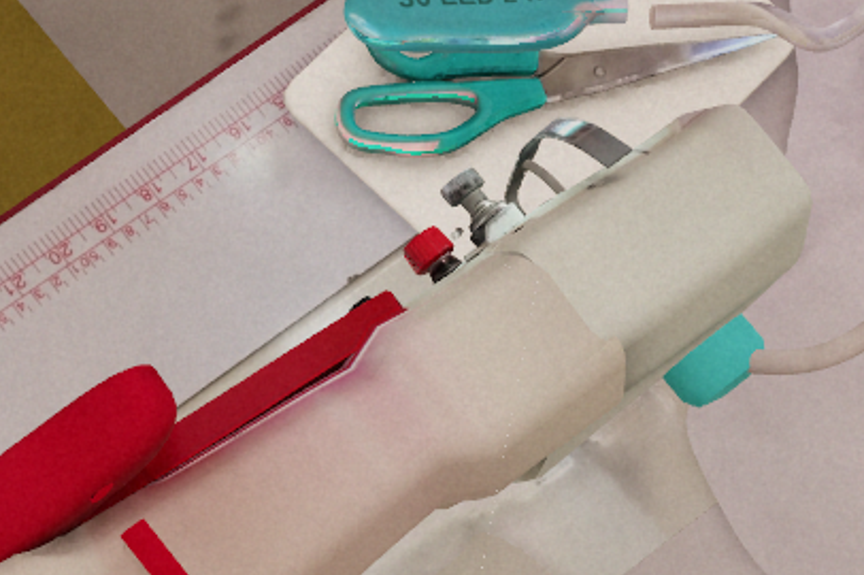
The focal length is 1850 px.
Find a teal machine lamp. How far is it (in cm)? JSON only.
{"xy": [554, 22], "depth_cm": 60.8}
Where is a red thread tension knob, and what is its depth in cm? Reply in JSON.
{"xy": [422, 245], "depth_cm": 70.7}
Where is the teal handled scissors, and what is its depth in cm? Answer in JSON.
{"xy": [492, 103], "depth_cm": 84.2}
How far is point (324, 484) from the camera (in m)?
0.564
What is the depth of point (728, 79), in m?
0.862
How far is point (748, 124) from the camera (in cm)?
60.0
